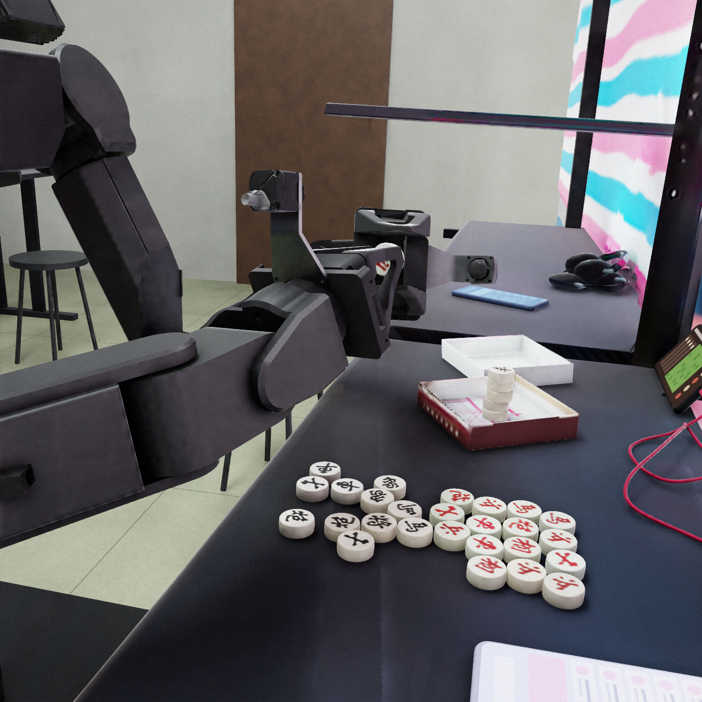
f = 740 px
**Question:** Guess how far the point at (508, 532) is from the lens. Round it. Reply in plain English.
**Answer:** Its depth is about 55 centimetres.

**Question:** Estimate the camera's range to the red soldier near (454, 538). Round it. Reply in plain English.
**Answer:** That's 53 centimetres.

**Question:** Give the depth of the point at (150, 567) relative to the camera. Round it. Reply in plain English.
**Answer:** 175 centimetres or so.

